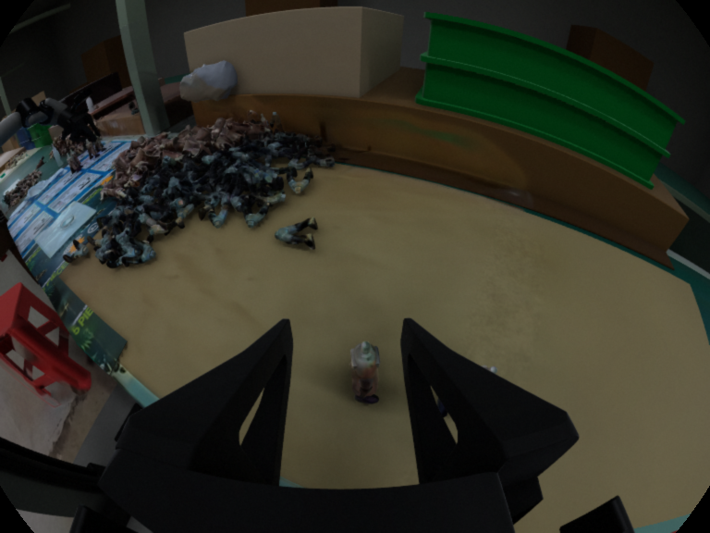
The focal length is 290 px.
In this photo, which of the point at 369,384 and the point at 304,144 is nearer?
the point at 369,384

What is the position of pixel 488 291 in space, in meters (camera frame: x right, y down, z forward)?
(0.130, 0.024, 0.258)

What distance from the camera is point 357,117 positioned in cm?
39.4

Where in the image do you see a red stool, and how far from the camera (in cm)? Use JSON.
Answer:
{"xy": [76, 381], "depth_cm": 70.5}

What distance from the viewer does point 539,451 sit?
0.04m

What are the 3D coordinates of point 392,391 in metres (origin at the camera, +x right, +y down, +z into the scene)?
(0.027, 0.092, 0.195)

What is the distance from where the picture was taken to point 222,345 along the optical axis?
214 mm

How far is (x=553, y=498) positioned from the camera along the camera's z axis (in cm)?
12.8

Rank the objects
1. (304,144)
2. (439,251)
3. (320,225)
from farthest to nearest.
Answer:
1. (304,144)
2. (320,225)
3. (439,251)

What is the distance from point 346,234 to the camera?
305mm

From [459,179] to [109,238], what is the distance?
492mm

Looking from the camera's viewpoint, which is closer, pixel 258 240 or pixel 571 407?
pixel 571 407

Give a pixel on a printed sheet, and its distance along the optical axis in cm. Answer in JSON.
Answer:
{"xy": [70, 312], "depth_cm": 21.4}

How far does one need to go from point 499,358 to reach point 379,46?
19.34 inches

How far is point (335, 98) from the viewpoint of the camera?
0.38 metres

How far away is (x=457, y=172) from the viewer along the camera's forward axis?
0.40 meters

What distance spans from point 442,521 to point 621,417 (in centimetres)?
29.0

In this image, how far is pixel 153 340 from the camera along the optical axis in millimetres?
210

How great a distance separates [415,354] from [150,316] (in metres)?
0.26
